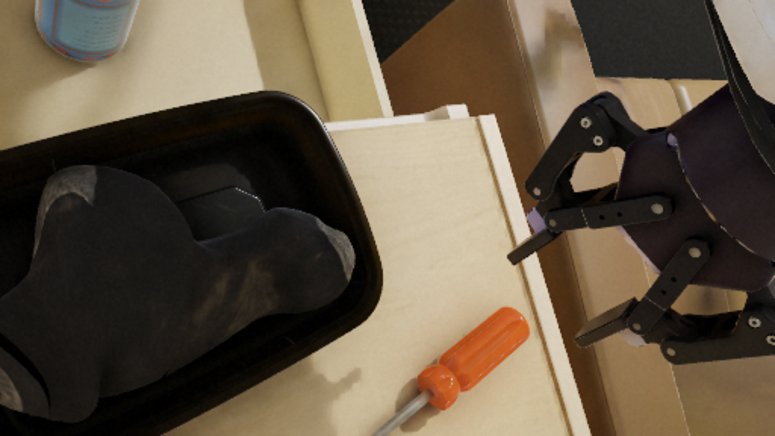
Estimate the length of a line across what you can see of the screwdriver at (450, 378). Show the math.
True span ≈ 2.4 cm
Opposite edges: (437, 363), (461, 392)
Span in the image = √((461 - 437)² + (392 - 363)²) = 38 px
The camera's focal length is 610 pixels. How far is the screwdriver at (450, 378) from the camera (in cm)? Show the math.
Depth = focal length × true span / span in the image = 610 × 2.4 / 38 = 38.5 cm
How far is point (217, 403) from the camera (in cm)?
30.7
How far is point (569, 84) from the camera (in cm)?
62.9
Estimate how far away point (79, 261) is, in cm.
25.0
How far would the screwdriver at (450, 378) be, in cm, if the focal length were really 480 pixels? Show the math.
Depth = focal length × true span / span in the image = 480 × 2.4 / 38 = 30.3 cm
